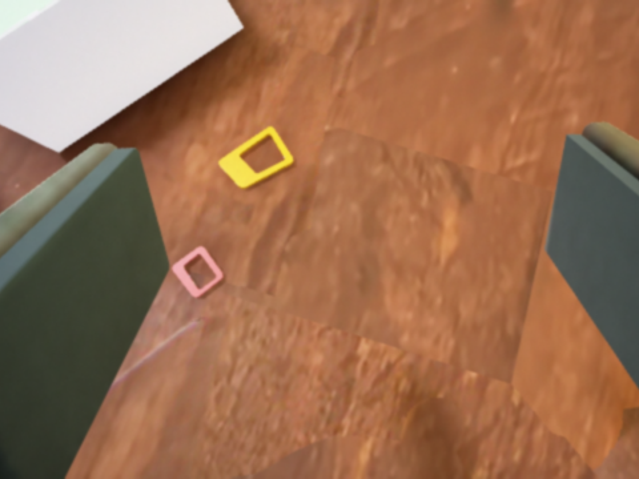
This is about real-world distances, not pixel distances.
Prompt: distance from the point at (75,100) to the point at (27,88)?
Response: 18 millimetres

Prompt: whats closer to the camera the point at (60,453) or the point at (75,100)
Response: the point at (60,453)

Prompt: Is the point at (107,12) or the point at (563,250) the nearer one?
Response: the point at (563,250)

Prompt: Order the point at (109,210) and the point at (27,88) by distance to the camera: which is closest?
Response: the point at (109,210)

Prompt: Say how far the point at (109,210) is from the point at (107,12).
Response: 137 millimetres

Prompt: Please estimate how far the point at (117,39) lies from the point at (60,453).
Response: 167 millimetres

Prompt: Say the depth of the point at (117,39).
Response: 183 millimetres

